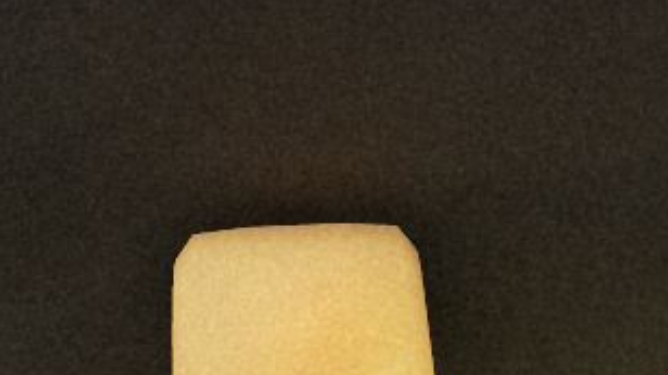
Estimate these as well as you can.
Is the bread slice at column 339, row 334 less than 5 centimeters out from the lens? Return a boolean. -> False
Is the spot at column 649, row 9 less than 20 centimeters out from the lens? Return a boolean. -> True
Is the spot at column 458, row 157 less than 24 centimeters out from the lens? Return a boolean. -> True
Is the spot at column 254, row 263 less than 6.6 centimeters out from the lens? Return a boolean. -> False
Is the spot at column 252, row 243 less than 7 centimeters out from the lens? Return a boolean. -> False
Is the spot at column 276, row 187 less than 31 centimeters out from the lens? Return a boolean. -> True
